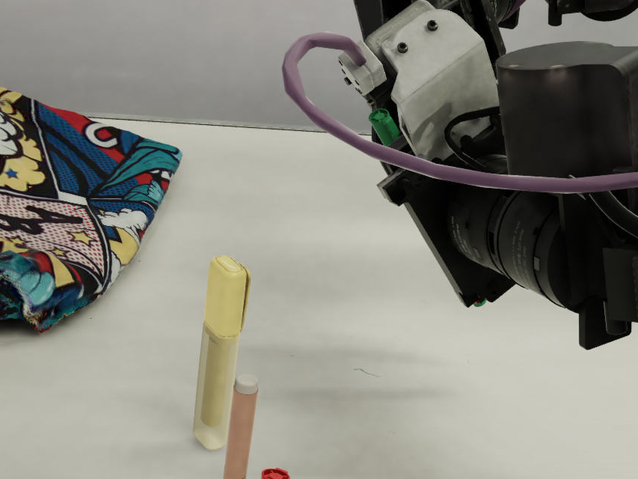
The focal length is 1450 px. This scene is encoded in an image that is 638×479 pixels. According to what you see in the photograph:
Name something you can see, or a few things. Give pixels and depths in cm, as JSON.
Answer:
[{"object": "salmon pink pen", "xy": [242, 406], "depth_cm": 69.4}, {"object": "yellow highlighter pen", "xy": [209, 406], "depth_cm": 82.2}, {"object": "green pen cap", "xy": [383, 123], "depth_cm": 82.8}, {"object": "yellow highlighter cap", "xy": [224, 296], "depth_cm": 78.7}]

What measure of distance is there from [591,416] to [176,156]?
1.300 feet

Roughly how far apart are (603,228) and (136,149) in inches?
21.57

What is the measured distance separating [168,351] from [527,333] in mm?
251

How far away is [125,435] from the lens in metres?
0.841

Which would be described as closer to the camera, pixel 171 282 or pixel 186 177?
pixel 171 282

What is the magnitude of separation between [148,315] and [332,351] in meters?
0.124

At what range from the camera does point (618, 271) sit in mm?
642

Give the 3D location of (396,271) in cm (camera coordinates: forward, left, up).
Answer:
(105.4, -5.6, -2.3)

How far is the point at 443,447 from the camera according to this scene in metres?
0.870

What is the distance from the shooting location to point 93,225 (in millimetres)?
1001

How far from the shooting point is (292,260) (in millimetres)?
1049

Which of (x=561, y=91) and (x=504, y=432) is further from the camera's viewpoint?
(x=504, y=432)

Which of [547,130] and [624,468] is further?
[624,468]

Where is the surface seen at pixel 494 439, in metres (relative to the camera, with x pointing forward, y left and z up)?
(0.884, -0.107, -0.122)

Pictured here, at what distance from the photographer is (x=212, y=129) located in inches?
48.52

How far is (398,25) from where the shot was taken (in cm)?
74.4

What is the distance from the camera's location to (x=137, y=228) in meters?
1.034
